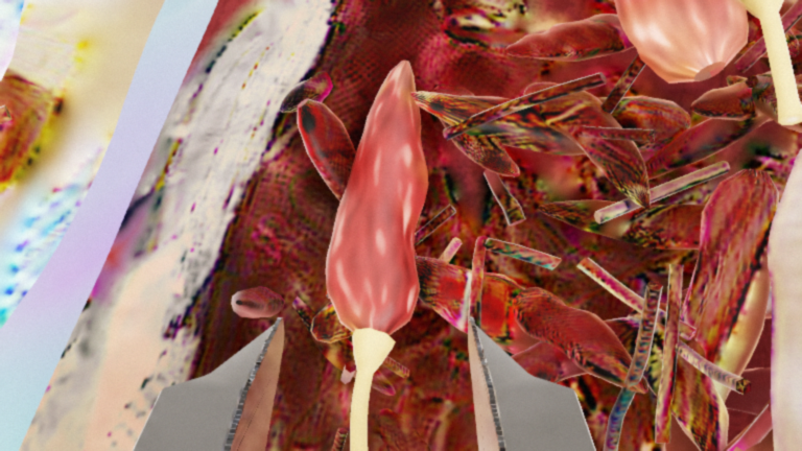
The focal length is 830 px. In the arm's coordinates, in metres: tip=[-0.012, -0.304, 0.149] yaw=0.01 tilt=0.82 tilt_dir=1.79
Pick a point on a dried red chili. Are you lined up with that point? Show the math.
Dried red chili: pixel (371, 283)
Spot straight below the gripper: (456, 424)
Error right in the image ≈ -0.012 m
Error up in the image ≈ 0.024 m
Image right, in the arm's axes = (cos(yaw), sin(yaw)) = (cos(0.01), sin(0.01)) = (1.000, 0.010)
Image up, in the arm's axes = (-sin(yaw), cos(yaw)) = (-0.010, 1.000)
Move = error right × image right + error up × image up = -0.012 × (1.000, 0.010) + 0.024 × (-0.010, 1.000) = (-0.012, 0.024) m
New position = tip + move = (-0.012, -0.304) + (-0.012, 0.024) = (-0.024, -0.280) m
Distance to move = √((-0.012)² + 0.024²) = 0.027 m
Lined up (within 0.02 m)? 0.027 ≥ 0.02, so no
